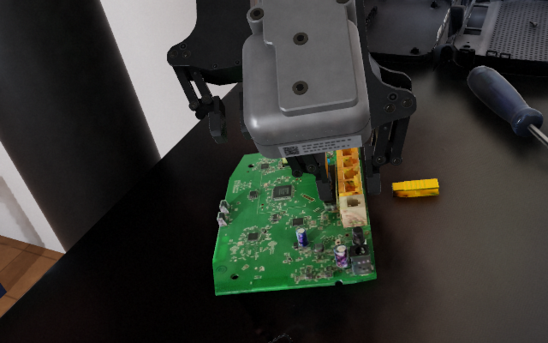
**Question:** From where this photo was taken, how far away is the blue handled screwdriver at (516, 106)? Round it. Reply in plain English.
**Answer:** About 39 centimeters.

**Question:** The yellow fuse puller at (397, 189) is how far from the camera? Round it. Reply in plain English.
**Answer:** 36 centimeters from the camera.

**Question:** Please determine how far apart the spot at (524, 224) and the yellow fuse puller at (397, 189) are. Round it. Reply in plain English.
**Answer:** About 8 centimeters apart.

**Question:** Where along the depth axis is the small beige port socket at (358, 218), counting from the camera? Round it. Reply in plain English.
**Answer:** It's 34 centimeters away.

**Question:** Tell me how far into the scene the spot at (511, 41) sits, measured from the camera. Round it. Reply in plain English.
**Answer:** The camera is 50 centimeters from the spot at (511, 41).

